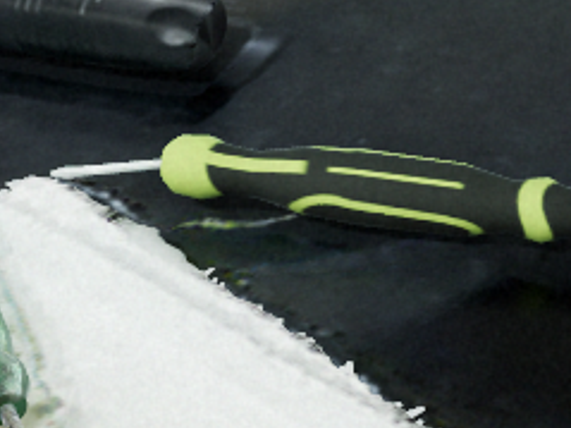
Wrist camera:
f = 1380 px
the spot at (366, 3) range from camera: 0.351 m.
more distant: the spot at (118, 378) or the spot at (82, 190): The spot at (82, 190).
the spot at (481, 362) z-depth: 0.246 m.
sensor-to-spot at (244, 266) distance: 0.272 m.
